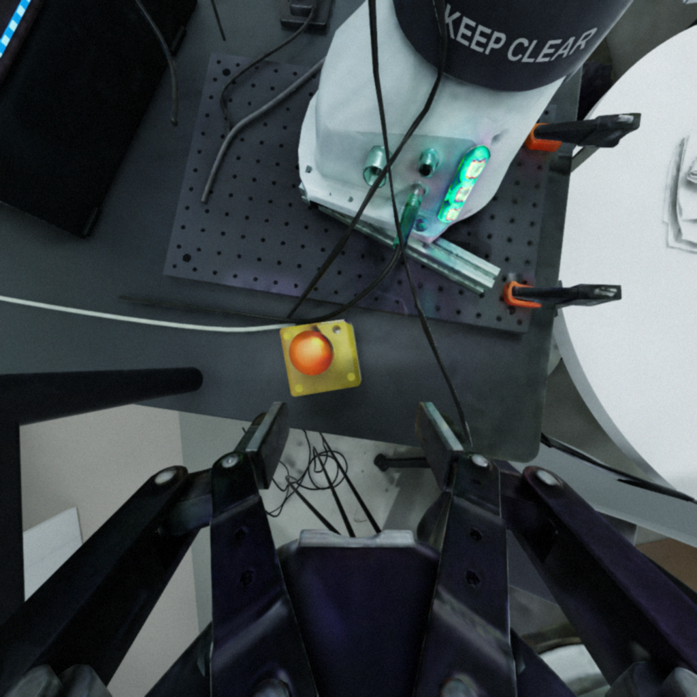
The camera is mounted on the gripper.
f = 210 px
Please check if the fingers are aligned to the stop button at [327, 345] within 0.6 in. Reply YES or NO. NO
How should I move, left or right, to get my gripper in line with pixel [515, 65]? right
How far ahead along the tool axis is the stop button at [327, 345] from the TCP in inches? 2.5
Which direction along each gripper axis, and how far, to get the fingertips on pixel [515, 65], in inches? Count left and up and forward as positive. [-3.5, +7.3, +1.9]
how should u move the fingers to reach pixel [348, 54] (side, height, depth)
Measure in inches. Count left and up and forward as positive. [+0.1, +9.1, +4.2]
